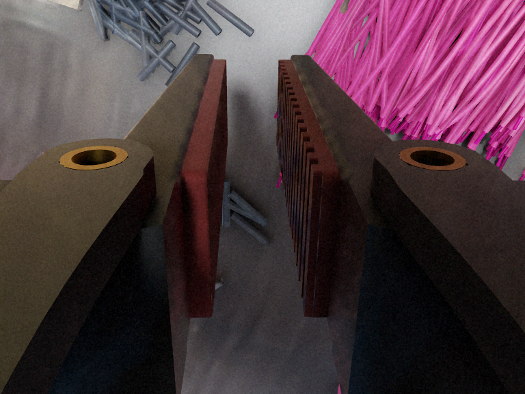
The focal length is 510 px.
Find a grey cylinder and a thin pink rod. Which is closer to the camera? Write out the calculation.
Grey cylinder: at (259, 234), depth ≈ 21.6 cm
Thin pink rod: at (400, 114), depth ≈ 17.4 cm
Depths: 17.4 < 21.6
Answer: thin pink rod
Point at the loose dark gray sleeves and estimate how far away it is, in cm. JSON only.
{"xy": [128, 7], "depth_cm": 19.3}
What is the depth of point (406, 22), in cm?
16.6
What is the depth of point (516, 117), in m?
0.184
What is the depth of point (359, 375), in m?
0.053
